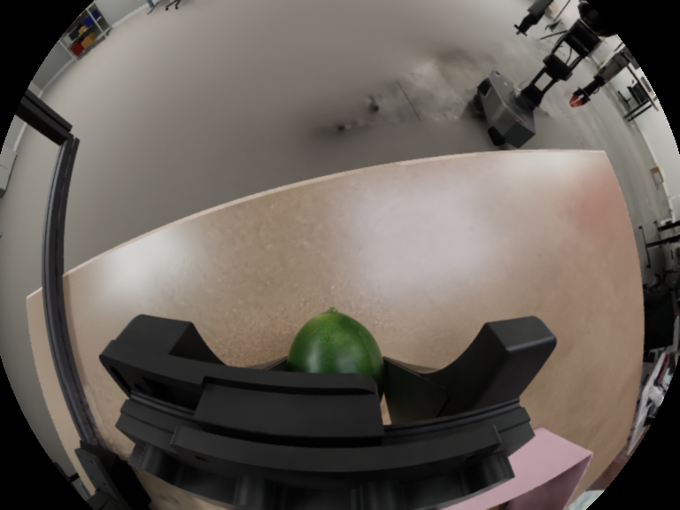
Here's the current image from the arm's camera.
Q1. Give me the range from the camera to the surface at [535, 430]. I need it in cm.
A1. About 21.8 cm.

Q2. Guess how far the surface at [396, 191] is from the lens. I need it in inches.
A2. About 10.6 in.

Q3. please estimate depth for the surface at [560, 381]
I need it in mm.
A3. About 235 mm.

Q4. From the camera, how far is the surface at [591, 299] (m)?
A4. About 0.257 m.

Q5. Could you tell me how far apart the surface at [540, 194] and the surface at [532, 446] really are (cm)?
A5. About 37.1 cm.

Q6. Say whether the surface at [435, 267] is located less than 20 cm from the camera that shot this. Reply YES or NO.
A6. NO.

